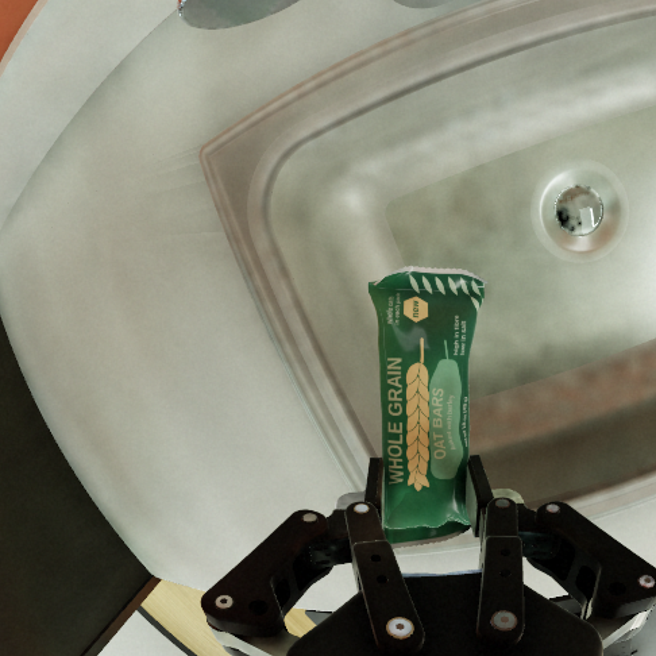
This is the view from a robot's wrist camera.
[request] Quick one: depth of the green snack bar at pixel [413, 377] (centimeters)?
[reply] 15.9
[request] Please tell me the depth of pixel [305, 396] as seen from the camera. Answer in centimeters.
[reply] 26.9
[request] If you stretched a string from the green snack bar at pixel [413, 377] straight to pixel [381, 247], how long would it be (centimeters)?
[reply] 19.2
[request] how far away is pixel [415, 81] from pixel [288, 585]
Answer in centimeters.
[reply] 23.6
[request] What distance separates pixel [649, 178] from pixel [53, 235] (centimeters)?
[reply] 58.3
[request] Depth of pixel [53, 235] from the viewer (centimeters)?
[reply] 34.8
